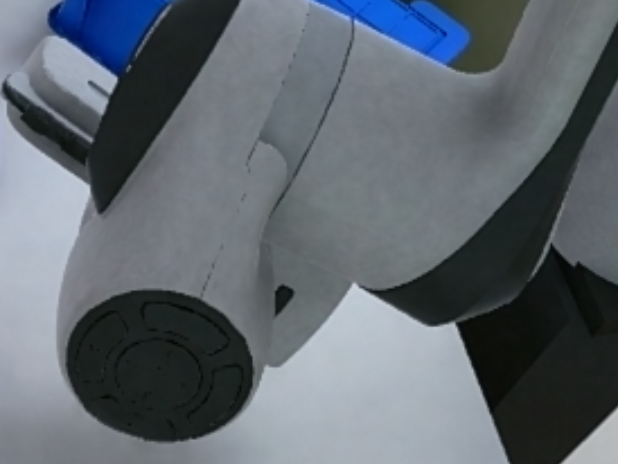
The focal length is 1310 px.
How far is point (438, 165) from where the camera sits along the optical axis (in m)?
0.491

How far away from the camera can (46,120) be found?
607mm

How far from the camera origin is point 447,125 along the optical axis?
49.5cm

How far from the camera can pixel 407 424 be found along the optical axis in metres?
0.796

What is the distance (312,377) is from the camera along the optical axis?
31.38 inches

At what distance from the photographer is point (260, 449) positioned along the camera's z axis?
761 millimetres

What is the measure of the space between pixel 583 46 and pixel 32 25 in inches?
20.43

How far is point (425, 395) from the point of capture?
811 millimetres

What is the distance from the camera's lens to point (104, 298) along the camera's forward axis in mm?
468

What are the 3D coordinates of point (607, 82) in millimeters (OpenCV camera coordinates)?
(108, -54, 472)

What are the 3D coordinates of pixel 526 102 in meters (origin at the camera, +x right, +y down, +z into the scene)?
(0.081, -0.048, 0.483)

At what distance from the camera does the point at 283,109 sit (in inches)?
18.82

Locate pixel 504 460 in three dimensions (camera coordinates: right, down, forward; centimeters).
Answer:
(11.9, 14.0, 80.0)
